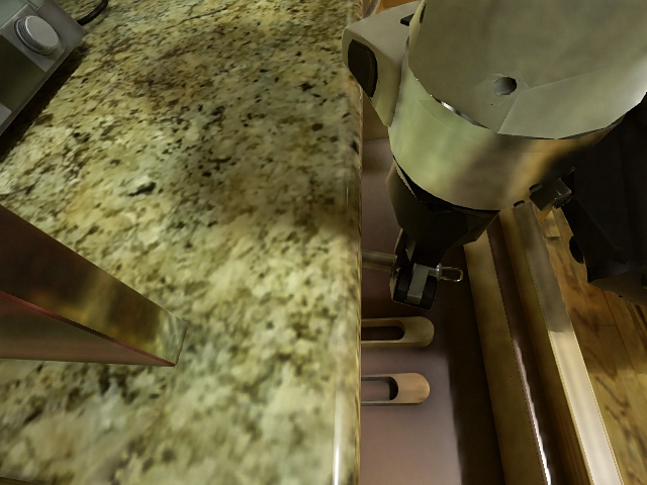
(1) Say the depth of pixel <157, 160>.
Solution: 280 millimeters.
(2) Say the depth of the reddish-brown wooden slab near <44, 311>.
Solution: 113 millimeters.
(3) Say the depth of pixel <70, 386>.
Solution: 187 millimeters.
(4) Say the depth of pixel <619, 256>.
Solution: 143 millimeters.
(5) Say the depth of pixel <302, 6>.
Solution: 380 millimeters.
